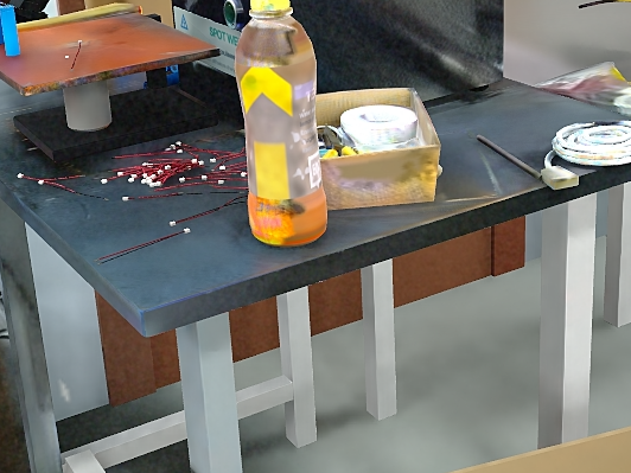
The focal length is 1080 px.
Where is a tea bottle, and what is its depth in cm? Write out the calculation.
Location: (286, 204)
Edges: (271, 10), (288, 247)
Apparent size = √((288 − 271)² + (247 − 10)²) = 238 px
Actual size ≈ 19.2 cm
Distance = focal length × actual size ÷ apparent size = 1080 × 19.2 ÷ 238 = 87.1 cm
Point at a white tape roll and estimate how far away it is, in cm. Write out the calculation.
Location: (384, 119)
Edges: (340, 124), (416, 124)
Apparent size = 416 − 340 = 76 px
Actual size ≈ 7.2 cm
Distance = focal length × actual size ÷ apparent size = 1080 × 7.2 ÷ 76 = 102.3 cm
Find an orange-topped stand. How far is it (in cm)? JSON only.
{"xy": [132, 117], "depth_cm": 119.0}
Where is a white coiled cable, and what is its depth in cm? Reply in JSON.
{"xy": [619, 149], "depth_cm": 98.3}
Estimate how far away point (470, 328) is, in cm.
218.2
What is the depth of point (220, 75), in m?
1.181
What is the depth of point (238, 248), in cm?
88.5
